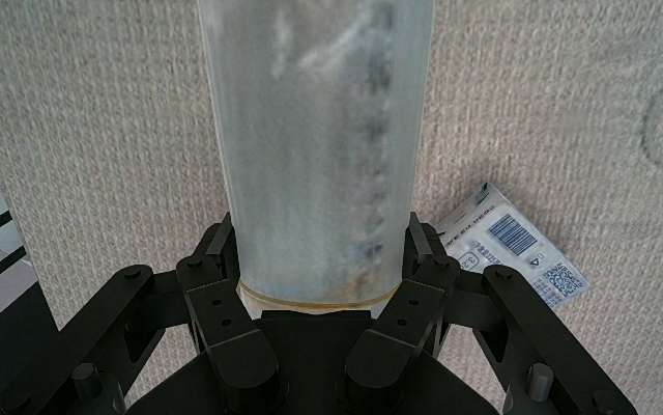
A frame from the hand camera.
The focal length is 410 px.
Distance of the point at (53,387) from the lens?
(A) 0.165m
(B) 0.304m
(C) 0.090m
(D) 0.049m
Answer: (C)
Where along the depth axis is the point at (193,372), counting from the camera?
(A) 0.375m
(B) 0.048m
(C) 0.095m
(D) 0.189m
Answer: (C)
how much farther is the point at (376,9) compared to the point at (200,403)
Answer: 0.021m
How far off is the point at (53,387) from the point at (124,359)?
(A) 0.037m
(B) 0.026m
Answer: (B)
